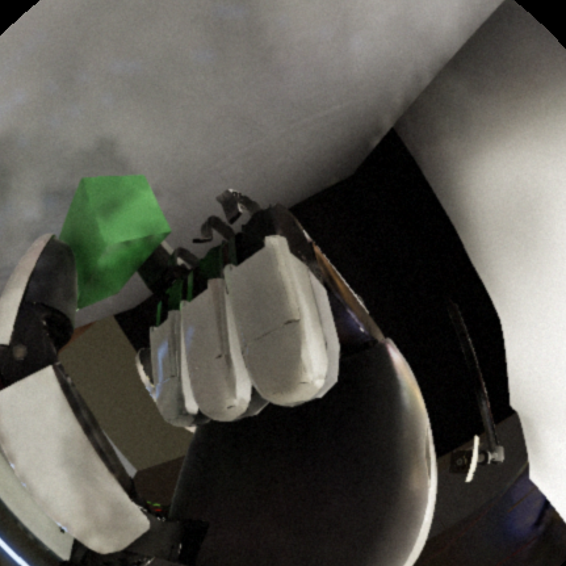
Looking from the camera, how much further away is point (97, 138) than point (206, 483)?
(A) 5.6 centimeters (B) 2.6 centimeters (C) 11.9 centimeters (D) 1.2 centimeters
(B)
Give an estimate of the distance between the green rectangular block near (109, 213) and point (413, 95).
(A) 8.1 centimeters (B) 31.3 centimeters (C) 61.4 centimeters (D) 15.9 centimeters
(B)
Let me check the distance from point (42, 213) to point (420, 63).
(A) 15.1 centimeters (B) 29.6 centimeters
(B)
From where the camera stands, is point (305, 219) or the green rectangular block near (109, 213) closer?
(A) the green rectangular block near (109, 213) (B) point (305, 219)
(A)
